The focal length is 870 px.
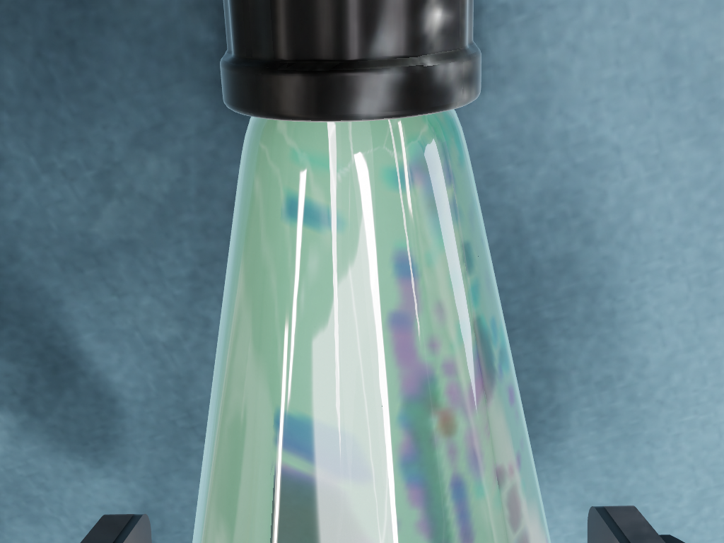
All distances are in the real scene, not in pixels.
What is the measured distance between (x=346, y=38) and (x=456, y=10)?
0.015m

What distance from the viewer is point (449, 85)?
10.1 cm

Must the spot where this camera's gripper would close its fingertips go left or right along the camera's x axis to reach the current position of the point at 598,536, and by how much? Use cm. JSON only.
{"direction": "right", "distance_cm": 3.7}

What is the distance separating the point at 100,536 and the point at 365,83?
0.271 feet

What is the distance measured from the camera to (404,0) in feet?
0.314

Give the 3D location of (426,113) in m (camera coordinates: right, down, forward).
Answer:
(0.007, -0.018, 0.100)

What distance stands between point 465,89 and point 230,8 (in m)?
0.030

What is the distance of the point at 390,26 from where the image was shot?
3.79 inches

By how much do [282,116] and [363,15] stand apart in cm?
1.5

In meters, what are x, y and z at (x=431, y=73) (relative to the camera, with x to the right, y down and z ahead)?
(0.008, -0.022, 0.099)

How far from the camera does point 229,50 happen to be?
109 mm

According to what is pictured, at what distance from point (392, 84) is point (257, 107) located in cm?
1.6

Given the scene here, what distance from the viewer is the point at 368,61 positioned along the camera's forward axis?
0.097 meters

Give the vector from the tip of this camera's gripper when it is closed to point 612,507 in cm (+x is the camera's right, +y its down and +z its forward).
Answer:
(3.9, -1.1, -0.8)

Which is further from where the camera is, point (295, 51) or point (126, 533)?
point (126, 533)

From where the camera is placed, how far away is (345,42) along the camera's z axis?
0.314 ft

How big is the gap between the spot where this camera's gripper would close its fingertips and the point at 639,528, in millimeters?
45

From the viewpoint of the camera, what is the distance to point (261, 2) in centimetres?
9.8

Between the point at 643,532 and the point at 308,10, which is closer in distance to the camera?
the point at 308,10

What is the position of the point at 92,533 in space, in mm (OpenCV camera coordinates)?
(-42, 41, 135)

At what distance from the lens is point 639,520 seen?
0.443 feet

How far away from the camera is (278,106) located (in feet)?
0.326

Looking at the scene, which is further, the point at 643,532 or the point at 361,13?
the point at 643,532
